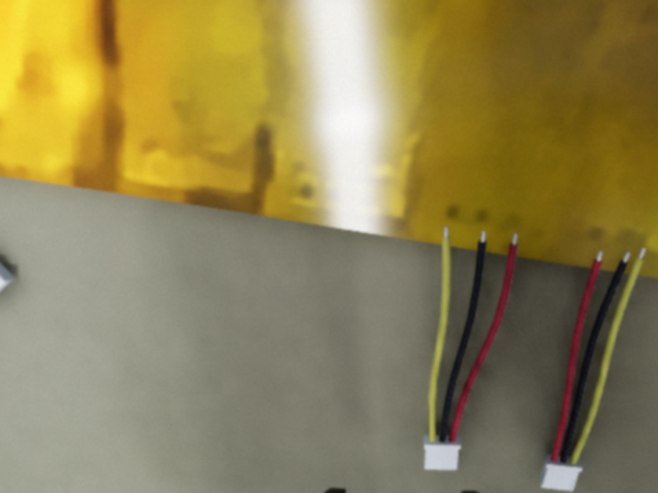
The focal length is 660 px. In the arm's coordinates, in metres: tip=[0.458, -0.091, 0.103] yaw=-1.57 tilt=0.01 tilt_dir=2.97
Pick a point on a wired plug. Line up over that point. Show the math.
Wired plug: pixel (437, 445)
Spot straight below the gripper: (406, 448)
Gap right in the picture ≈ 0.006 m
Gap up in the picture ≈ 0.004 m
Picture right, in the arm's axes = (cos(yaw), sin(yaw)) = (cos(-1.57), sin(-1.57)) = (0.001, -1.000)
Picture up, in the arm's axes = (-sin(yaw), cos(yaw)) = (1.000, 0.001)
Move = gap right × picture right + gap up × picture up = 0.006 × (0.001, -1.000) + 0.004 × (1.000, 0.001) = (0.004, -0.006) m
Target = tip + move = (0.458, -0.091) + (0.004, -0.006) = (0.462, -0.097) m
Length of the move = √(0.004² + (-0.006)²) = 0.007 m
Already lined up (within 0.02 m)? 0.007 < 0.02, so yes
